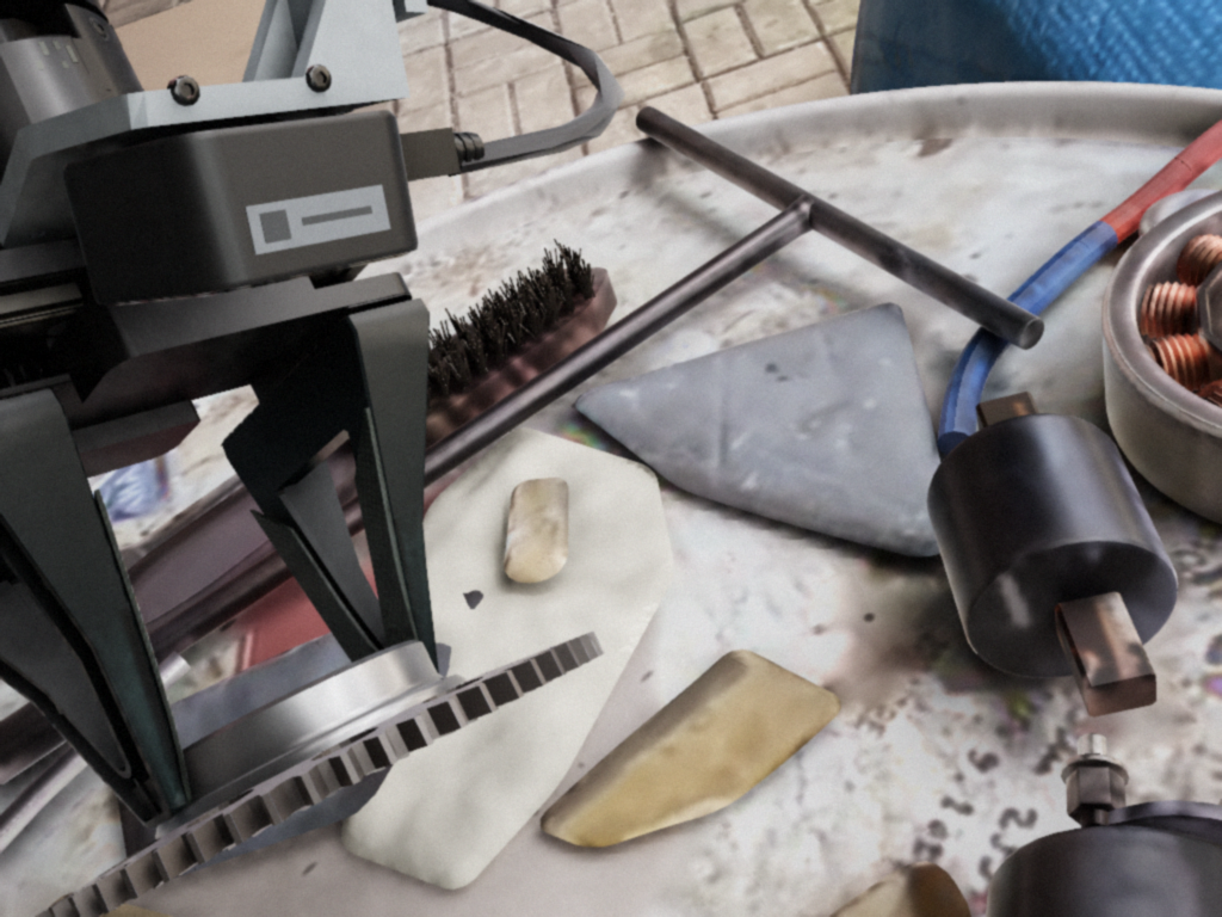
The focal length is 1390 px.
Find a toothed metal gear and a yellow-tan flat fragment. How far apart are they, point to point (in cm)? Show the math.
Toothed metal gear: pixel (312, 732), depth ≈ 24.9 cm
Yellow-tan flat fragment: pixel (781, 717), depth ≈ 32.9 cm
Offset in the image plane ≈ 9.5 cm
Depth offset = 32.9 - 24.9 = 8.0 cm
Distance = √(offset in the image plane² + depth offset²) = √(9.5² + 8.0²) = 12.4 cm
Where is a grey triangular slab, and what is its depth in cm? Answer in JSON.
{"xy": [761, 441], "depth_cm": 39.7}
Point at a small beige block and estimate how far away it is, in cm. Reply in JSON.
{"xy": [525, 562], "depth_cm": 38.0}
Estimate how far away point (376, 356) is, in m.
0.286
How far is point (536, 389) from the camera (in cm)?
42.3
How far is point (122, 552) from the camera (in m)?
0.444
